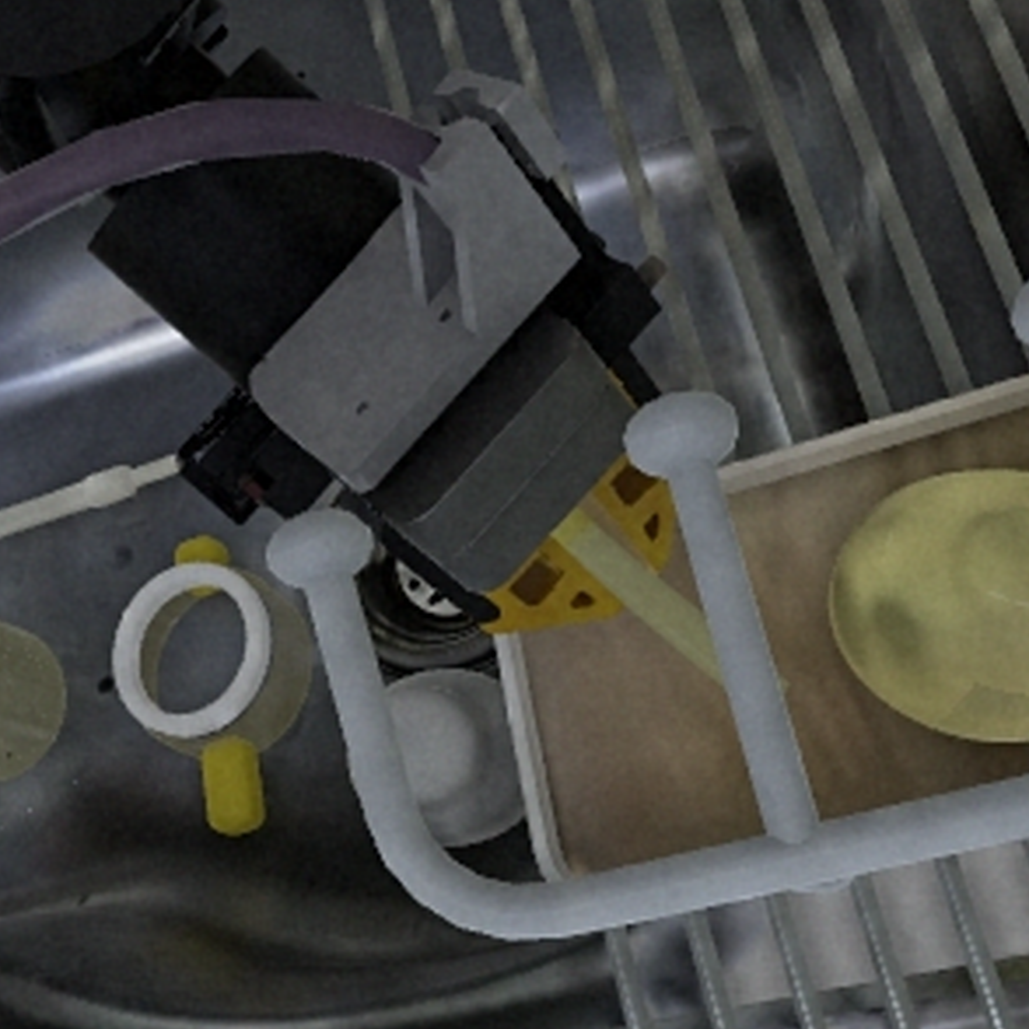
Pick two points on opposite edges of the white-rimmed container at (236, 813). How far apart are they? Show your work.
Physical size ≈ 8.1 cm
Opposite edges: (152, 734), (304, 625)
Size in pixels = √((304 − 152)² + (734 − 625)²) = 187 px
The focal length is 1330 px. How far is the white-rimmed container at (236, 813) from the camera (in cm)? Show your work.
Depth = focal length × physical size / size in pixels = 1330 × 8.1 / 187 = 57.6 cm
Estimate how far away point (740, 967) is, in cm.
32.9
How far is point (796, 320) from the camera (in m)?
0.56
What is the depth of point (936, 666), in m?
0.28
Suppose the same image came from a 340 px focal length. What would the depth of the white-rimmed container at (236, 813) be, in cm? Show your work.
Depth = focal length × physical size / size in pixels = 340 × 8.1 / 187 = 14.7 cm
